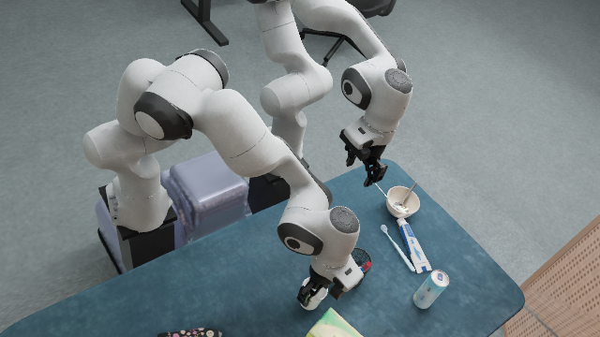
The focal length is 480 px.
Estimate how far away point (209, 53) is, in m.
0.956
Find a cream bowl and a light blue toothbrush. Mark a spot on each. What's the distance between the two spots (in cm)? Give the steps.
Cream bowl: at (396, 197), depth ≈ 168.6 cm
Light blue toothbrush: at (405, 259), depth ≈ 152.5 cm
Offset across the image ≈ 19.1 cm
Depth offset = 168.6 − 152.5 = 16.1 cm
Total distance = √(offset across the image² + depth offset²) = √(19.1² + 16.1²) = 25.0 cm
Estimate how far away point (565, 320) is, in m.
1.822
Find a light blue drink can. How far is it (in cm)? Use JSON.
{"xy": [426, 300], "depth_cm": 138.9}
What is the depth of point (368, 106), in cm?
113.1
